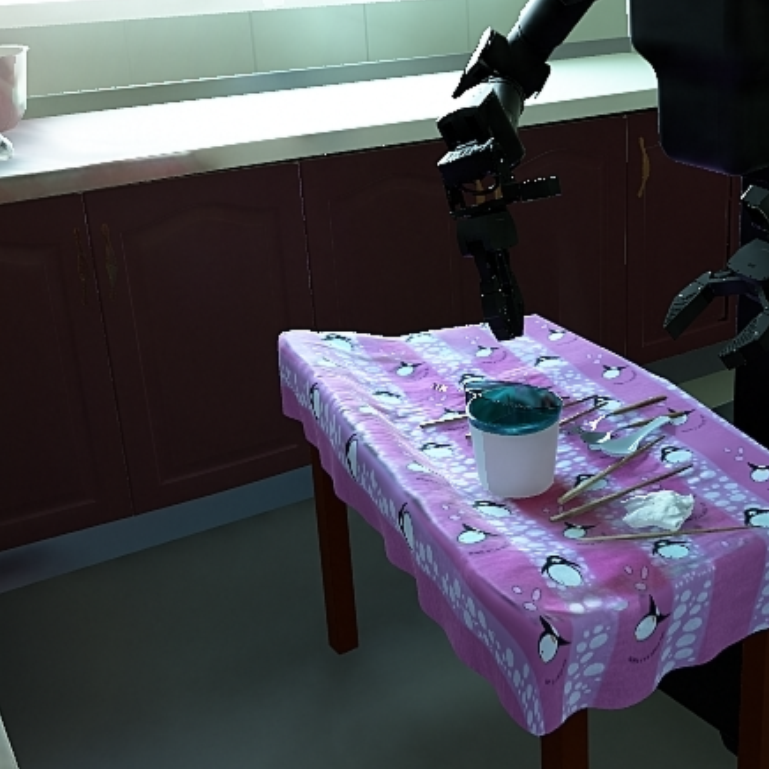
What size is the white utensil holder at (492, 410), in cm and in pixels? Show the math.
True size ≈ 15.7 cm
Edge pixels: (513, 382), (513, 497)
Apparent size = 497 - 382 = 115 px
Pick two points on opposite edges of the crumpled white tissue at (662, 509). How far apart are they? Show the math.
True size ≈ 8.4 cm
Edge pixels: (626, 508), (690, 511)
Apparent size = √((690 - 626)² + (511 - 508)²) = 64 px
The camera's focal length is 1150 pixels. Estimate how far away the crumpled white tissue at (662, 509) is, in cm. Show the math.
Distance from the camera = focal length · true size / apparent size = 1150 · 8.4 / 64 = 150.9 cm
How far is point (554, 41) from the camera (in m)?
1.902
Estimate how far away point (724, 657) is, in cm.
166.2
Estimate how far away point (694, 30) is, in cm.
154.9
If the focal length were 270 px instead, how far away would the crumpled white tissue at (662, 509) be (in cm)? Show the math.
Distance from the camera = focal length · true size / apparent size = 270 · 8.4 / 64 = 35.4 cm
